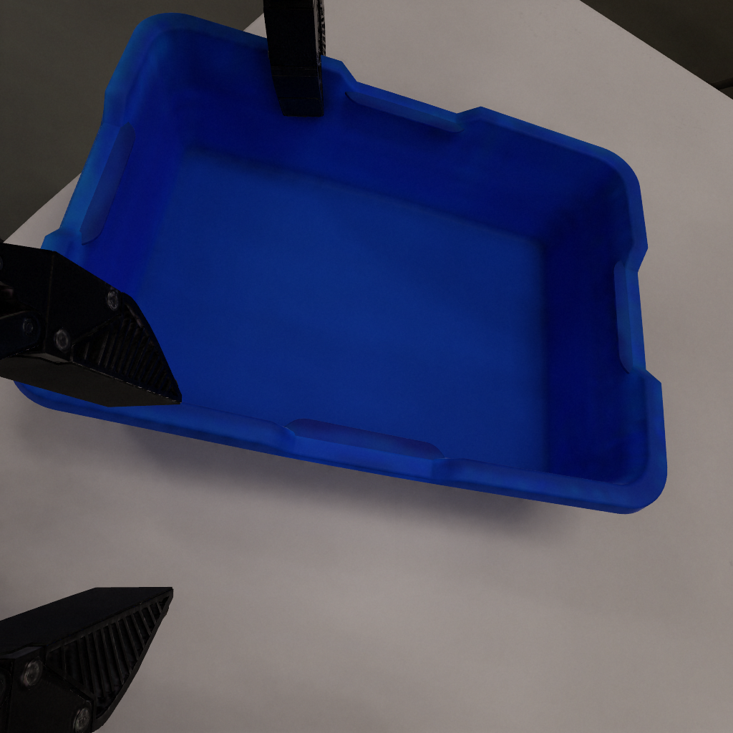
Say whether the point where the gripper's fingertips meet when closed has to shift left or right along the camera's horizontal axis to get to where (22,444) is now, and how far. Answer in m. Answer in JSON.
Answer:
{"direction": "left", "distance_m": 0.106}

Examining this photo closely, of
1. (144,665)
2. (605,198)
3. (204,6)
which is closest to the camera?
(144,665)

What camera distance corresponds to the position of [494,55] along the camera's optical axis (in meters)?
0.501

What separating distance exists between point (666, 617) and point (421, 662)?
0.163 metres

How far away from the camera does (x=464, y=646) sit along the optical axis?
12.35 inches

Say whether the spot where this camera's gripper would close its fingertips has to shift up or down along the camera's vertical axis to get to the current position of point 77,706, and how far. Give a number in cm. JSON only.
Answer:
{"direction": "down", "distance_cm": 3.4}

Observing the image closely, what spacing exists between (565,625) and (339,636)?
13.5cm

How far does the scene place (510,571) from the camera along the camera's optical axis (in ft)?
1.102

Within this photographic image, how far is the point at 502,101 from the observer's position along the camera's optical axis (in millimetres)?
482

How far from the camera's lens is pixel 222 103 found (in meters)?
0.355

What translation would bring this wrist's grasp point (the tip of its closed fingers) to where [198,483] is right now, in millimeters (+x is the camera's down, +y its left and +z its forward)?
(22, 19, 120)

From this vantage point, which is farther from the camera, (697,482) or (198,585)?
(697,482)

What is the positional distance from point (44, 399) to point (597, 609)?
1.054 ft

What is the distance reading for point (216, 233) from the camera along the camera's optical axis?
1.193ft

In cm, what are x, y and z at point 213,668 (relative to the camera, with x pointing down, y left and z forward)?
(14.9, 7.6, 28.0)

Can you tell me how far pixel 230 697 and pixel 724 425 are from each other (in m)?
0.378

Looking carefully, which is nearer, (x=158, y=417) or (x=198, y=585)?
(x=158, y=417)

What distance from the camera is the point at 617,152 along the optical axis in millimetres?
496

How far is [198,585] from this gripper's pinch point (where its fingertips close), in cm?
12.5

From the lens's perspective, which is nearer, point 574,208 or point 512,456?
point 512,456

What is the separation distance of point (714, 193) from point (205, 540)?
20.28 inches

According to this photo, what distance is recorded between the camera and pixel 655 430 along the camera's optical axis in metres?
0.300

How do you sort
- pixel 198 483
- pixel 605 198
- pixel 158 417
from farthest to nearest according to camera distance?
1. pixel 605 198
2. pixel 198 483
3. pixel 158 417

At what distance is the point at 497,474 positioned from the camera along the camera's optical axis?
0.267 meters

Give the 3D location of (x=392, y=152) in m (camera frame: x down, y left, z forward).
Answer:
(-0.143, -0.017, 0.378)

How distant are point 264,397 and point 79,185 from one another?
145 millimetres

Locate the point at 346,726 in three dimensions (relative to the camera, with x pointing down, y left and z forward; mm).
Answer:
(182, 10, 285)
